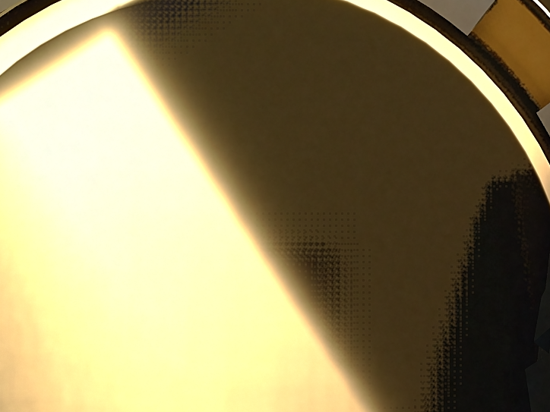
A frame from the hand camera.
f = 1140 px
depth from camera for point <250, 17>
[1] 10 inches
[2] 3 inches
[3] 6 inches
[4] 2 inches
2
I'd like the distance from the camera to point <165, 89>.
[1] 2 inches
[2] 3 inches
2
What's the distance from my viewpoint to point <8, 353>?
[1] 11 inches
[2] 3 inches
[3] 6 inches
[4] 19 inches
2
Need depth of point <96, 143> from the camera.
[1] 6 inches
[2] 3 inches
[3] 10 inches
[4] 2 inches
2
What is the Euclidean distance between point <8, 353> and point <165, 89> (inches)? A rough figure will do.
1 inch
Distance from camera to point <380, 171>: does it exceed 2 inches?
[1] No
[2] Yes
2
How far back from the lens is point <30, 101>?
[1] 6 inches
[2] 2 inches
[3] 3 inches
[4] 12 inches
3
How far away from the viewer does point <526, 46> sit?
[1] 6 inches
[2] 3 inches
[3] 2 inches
2
